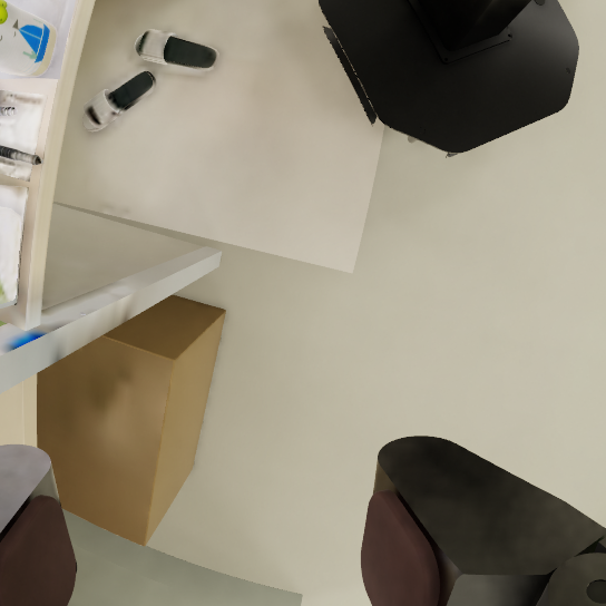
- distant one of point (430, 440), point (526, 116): point (526, 116)
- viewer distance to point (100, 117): 97.9 cm
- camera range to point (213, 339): 106.8 cm
